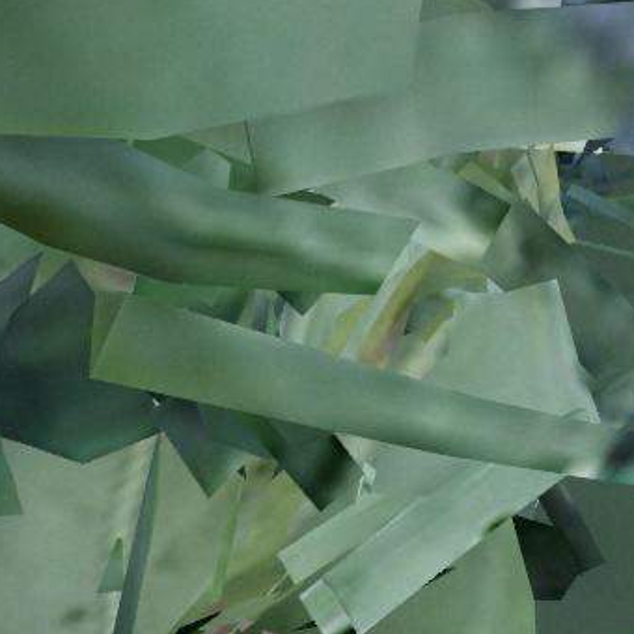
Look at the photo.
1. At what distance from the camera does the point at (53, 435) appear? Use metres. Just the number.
0.085
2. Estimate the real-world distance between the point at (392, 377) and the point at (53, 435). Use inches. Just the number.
2.2
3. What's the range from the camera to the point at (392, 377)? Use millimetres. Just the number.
42
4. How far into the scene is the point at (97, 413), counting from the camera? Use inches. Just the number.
3.5
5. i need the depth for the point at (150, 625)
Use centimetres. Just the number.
10.8
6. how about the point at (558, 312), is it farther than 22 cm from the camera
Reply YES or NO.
NO
